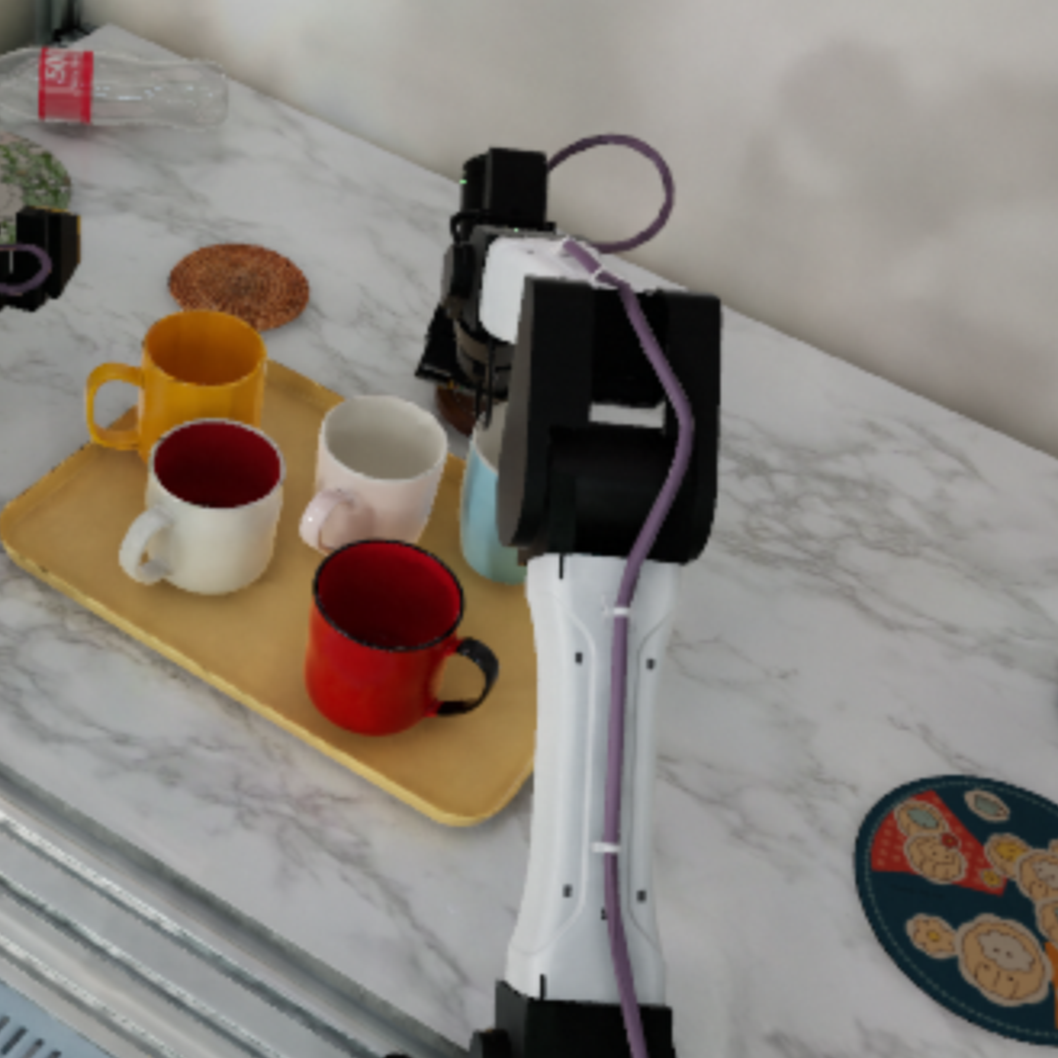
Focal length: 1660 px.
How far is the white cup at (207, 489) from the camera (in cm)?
106.6
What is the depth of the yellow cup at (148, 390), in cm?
109.2
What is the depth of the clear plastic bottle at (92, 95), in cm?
135.2
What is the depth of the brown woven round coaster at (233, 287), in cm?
130.6
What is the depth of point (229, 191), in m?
1.389
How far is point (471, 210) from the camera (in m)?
1.027
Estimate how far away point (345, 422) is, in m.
1.067
